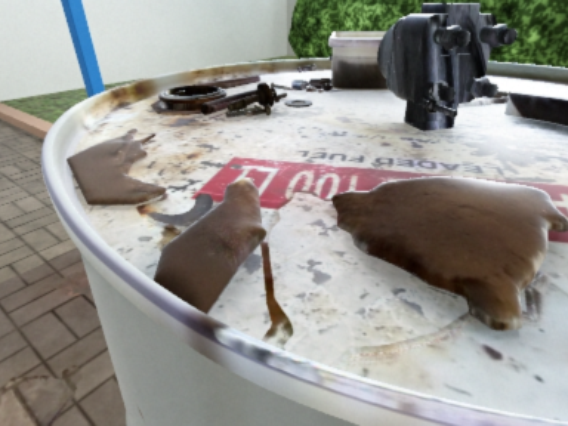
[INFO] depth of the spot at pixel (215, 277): 123 millimetres
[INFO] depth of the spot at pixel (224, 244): 136 millimetres
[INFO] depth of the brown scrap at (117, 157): 239 millimetres
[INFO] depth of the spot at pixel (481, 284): 117 millimetres
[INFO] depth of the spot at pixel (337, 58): 416 millimetres
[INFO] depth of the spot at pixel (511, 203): 150 millimetres
